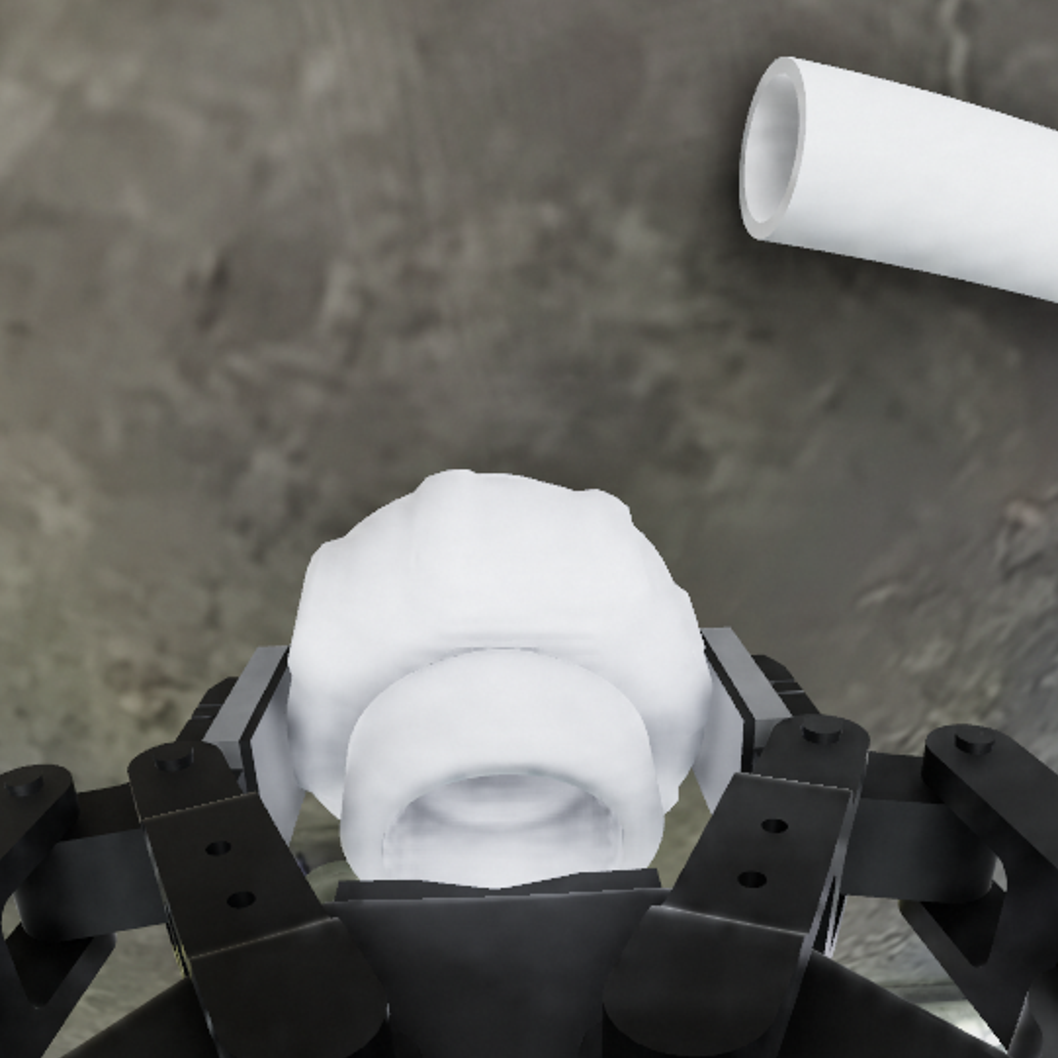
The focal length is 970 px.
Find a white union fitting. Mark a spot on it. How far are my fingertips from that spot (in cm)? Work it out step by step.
Where the fingertips would meet: pixel (497, 696), depth ≈ 15.6 cm
White union fitting: pixel (435, 642), depth ≈ 12.5 cm
Forward = object depth - fingertip depth = 12.5 - 15.6 = -3.1 cm
Right of the fingertips ≈ -0.7 cm
Down from the fingertips ≈ -1.0 cm
Straight-line distance = sqrt(forward^2 + right^2 + down^2) = sqrt((-3.1)^2 + (-0.7)^2 + (-1.0)^2) = 3.3 cm
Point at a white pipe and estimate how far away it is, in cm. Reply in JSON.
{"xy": [976, 163], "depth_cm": 13.2}
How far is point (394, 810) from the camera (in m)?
0.116
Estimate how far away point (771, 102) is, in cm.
14.8
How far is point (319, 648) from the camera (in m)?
0.126
